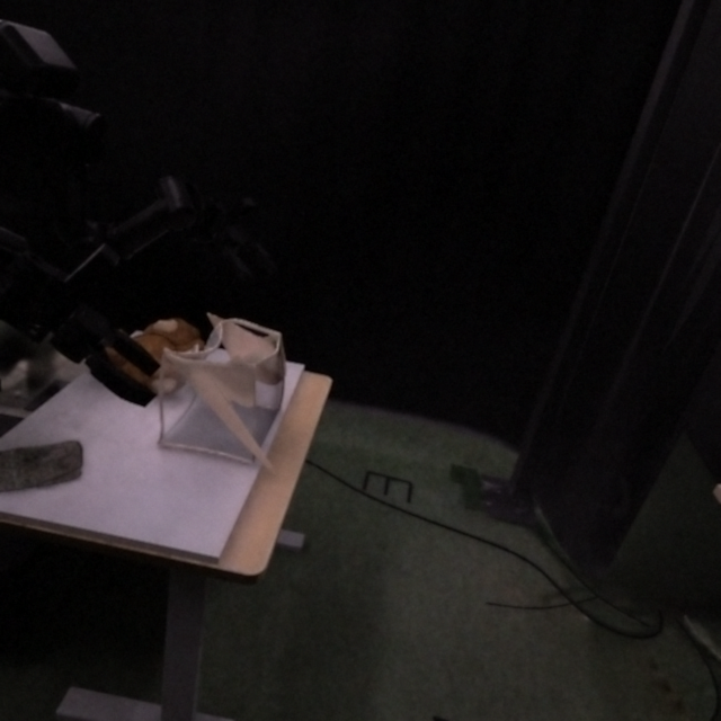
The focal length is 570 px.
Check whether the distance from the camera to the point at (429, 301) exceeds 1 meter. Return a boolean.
true
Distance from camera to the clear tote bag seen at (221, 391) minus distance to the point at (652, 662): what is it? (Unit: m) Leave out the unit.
-0.57
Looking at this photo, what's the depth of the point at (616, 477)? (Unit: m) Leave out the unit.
1.80
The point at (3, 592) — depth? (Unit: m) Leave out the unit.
1.22
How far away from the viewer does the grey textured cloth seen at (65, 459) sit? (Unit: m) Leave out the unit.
1.11
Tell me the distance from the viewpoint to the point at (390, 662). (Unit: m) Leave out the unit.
1.56
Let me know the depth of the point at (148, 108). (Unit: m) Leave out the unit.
2.07
